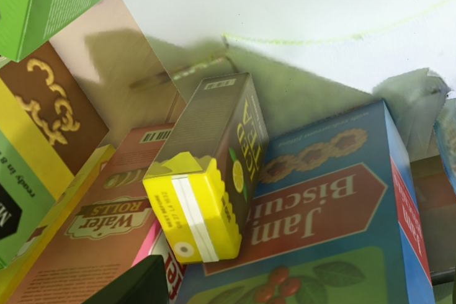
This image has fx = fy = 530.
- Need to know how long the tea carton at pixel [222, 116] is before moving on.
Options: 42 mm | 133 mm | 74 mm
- 133 mm
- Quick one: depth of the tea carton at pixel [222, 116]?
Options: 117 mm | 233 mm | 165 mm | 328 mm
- 328 mm
